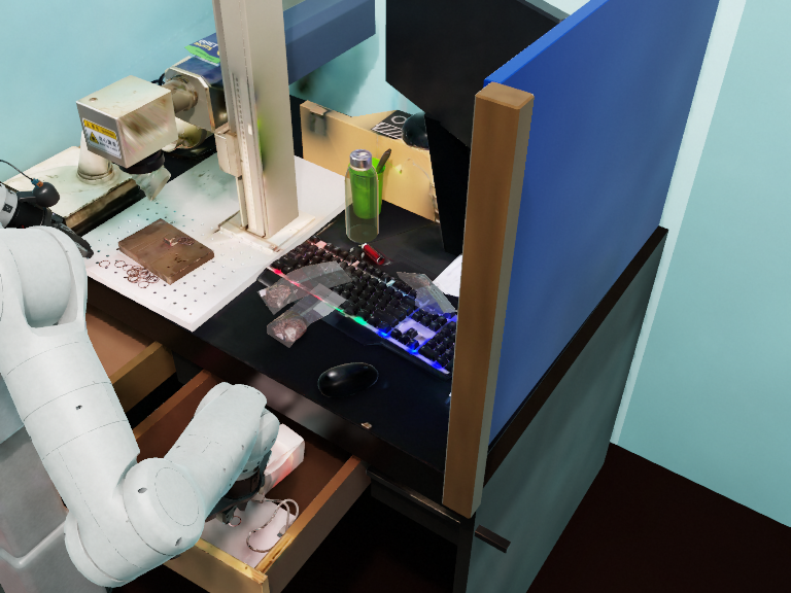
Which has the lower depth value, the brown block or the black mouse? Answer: the black mouse
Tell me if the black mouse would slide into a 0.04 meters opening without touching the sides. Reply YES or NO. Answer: NO
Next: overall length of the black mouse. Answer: ~0.10 meters
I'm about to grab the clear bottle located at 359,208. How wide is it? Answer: ~0.06 meters
